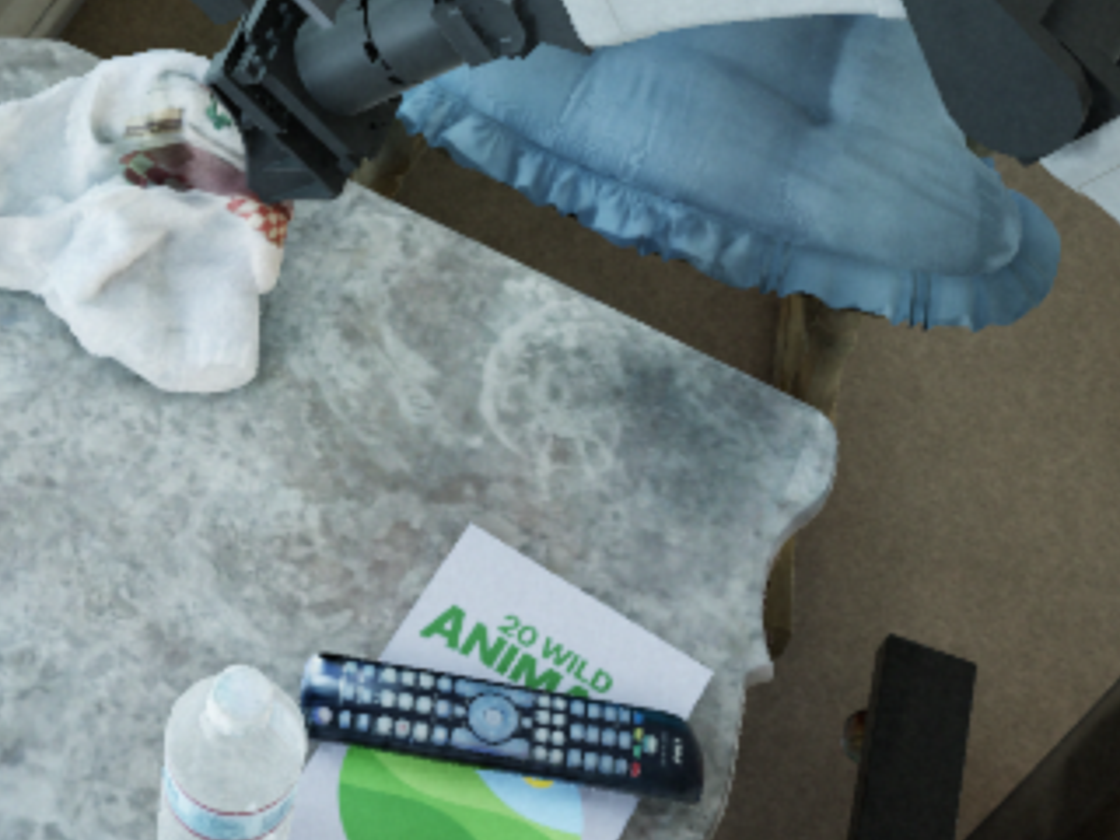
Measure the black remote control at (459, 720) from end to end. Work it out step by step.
Physical size ≈ 21.1 cm
Opposite edges: (301, 693), (702, 762)
Size in pixels = sqrt((702 - 301)^2 + (762 - 693)^2) = 407 px
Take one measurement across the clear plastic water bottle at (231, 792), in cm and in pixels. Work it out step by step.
Physical size ≈ 6.1 cm
Opposite edges: (161, 785), (293, 800)
Size in pixels = sqrt((293 - 161)^2 + (800 - 785)^2) = 133 px
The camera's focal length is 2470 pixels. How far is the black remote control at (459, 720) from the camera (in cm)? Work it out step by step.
Depth = focal length * physical size / size in pixels = 2470 * 21.1 / 407 = 128.1 cm
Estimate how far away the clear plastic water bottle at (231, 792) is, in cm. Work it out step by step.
Depth = focal length * physical size / size in pixels = 2470 * 6.1 / 133 = 113.3 cm
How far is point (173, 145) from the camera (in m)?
1.394
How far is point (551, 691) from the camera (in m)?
1.289
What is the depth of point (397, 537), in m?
1.356
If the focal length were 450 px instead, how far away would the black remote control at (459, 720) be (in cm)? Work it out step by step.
Depth = focal length * physical size / size in pixels = 450 * 21.1 / 407 = 23.3 cm
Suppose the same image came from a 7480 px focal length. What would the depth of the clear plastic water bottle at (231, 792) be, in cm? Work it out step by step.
Depth = focal length * physical size / size in pixels = 7480 * 6.1 / 133 = 343.1 cm
